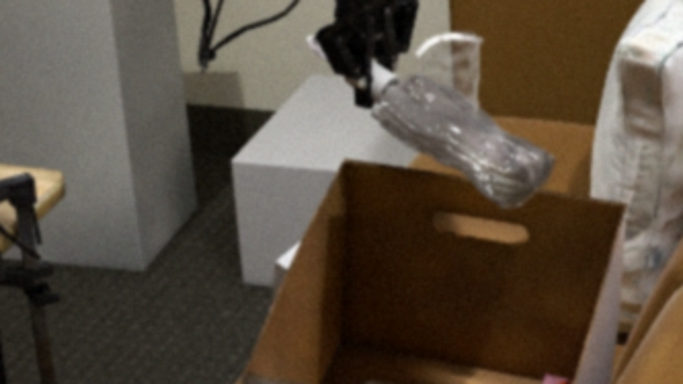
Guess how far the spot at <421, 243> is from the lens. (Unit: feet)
8.5 ft.
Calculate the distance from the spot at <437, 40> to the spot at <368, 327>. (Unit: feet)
1.3 ft.
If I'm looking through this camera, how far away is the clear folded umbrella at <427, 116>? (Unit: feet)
7.9 ft.
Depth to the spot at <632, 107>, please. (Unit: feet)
8.8 ft.
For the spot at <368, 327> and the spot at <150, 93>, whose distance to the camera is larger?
The spot at <150, 93>.
